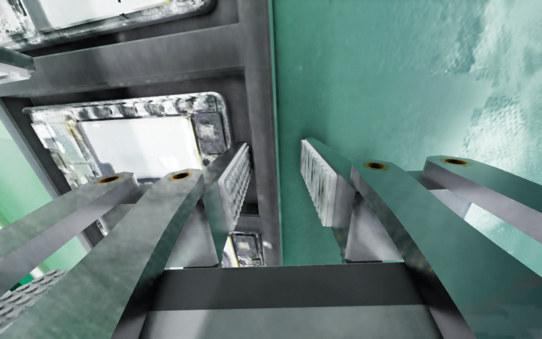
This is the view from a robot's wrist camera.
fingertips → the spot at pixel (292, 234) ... 3 in
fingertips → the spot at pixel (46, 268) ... 17 in
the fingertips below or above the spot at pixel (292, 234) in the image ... Above
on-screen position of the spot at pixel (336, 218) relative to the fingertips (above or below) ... Below
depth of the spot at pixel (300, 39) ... 3 in
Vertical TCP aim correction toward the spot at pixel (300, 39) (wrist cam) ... Up
